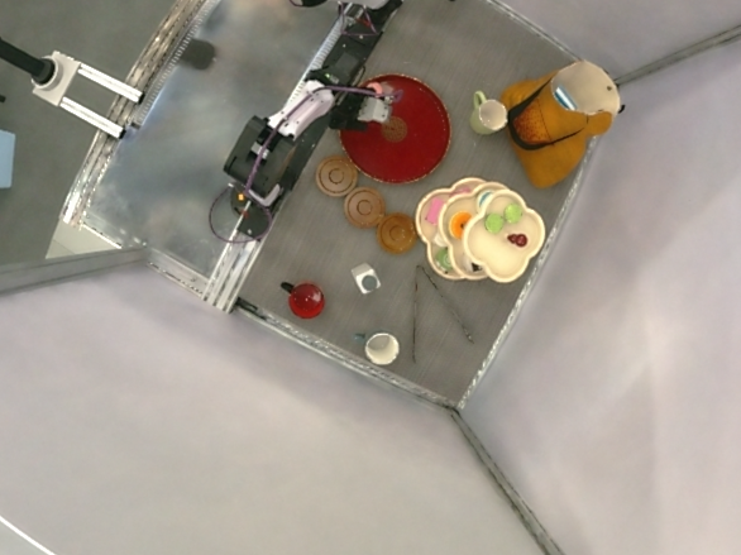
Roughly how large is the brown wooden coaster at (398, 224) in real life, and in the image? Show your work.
Actual size ≈ 10.9 cm
Edge pixels: (382, 247), (411, 218)
Size in pixels = sqrt((411 - 382)^2 + (247 - 218)^2) = 41 px
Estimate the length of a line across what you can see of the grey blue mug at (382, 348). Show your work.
Actual size ≈ 9.7 cm
Edge pixels: (367, 331), (392, 360)
Size in pixels = sqrt((392 - 367)^2 + (360 - 331)^2) = 38 px
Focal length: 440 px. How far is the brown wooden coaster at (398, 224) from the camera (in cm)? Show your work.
Distance from the camera = focal length * actual size / size in pixels = 440 * 10.9 / 41 = 117.0 cm
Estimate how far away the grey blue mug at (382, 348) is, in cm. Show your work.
Distance from the camera = focal length * actual size / size in pixels = 440 * 9.7 / 38 = 112.3 cm
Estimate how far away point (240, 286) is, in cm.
114.7
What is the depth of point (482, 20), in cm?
115.4
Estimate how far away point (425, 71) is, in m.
1.151
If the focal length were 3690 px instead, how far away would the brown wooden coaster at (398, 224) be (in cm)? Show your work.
Distance from the camera = focal length * actual size / size in pixels = 3690 * 10.9 / 41 = 981.0 cm
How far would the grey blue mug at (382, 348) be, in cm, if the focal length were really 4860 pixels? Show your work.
Distance from the camera = focal length * actual size / size in pixels = 4860 * 9.7 / 38 = 1240.6 cm
